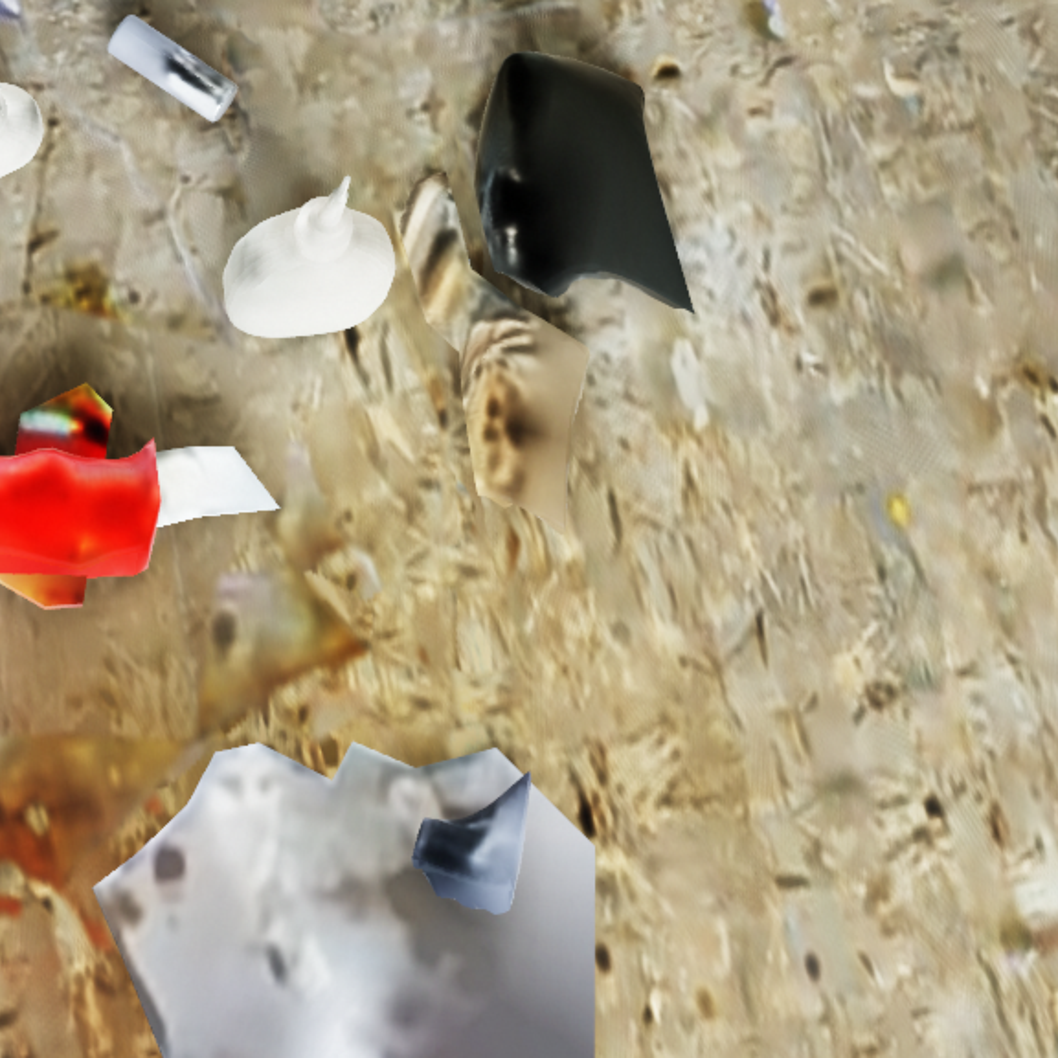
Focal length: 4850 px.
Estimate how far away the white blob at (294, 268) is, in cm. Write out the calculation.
Actual size ≈ 5.3 cm
Edge pixels: (222, 277), (394, 256)
Apparent size = sqrt((394 - 222)^2 + (277 - 256)^2) = 173 px
Depth = focal length * actual size / apparent size = 4850 * 5.3 / 173 = 148.6 cm
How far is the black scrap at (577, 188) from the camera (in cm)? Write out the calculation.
Actual size ≈ 5.6 cm
Edge pixels: (479, 211), (655, 171)
Apparent size = sqrt((655 - 479)^2 + (211 - 171)^2) = 180 px
Depth = focal length * actual size / apparent size = 4850 * 5.6 / 180 = 150.9 cm
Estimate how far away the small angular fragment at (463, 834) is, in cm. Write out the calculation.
Actual size ≈ 3.1 cm
Edge pixels: (420, 827), (523, 844)
Apparent size = sqrt((523 - 420)^2 + (844 - 827)^2) = 104 px
Depth = focal length * actual size / apparent size = 4850 * 3.1 / 104 = 144.6 cm
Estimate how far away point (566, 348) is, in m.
1.490
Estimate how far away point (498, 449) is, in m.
1.479
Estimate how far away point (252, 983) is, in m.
1.439
